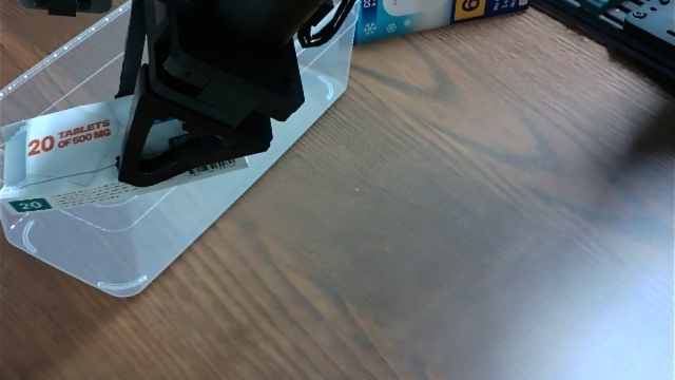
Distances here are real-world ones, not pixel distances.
The estimated distance from the spot at column 333, row 116 to the spot at column 615, row 84 is 24.4 cm.
The estimated distance from the spot at column 323, row 194 to the spot at column 320, row 328 is 12.9 cm.
The estimated distance from the spot at column 83, row 309 to the spot at column 22, row 366 is 5.6 cm.
